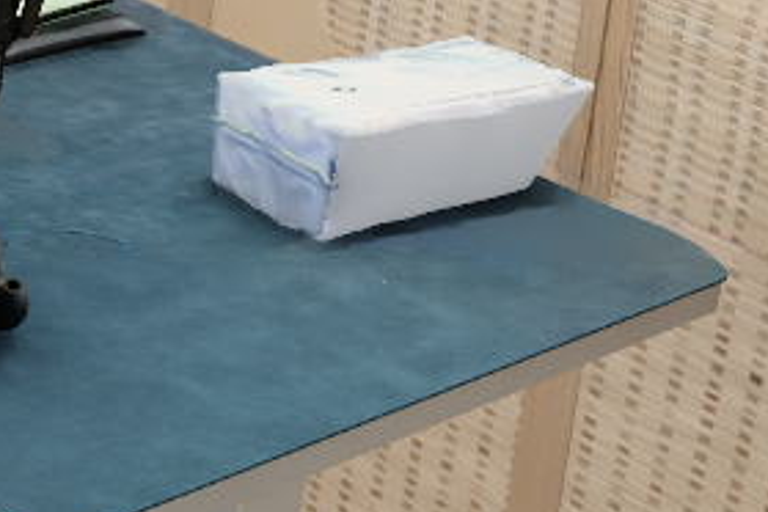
1. What is the longest measurement of the white tissue pack?
0.27 meters
2. If I'm looking through this camera, how far away is the white tissue pack?
2.32 meters
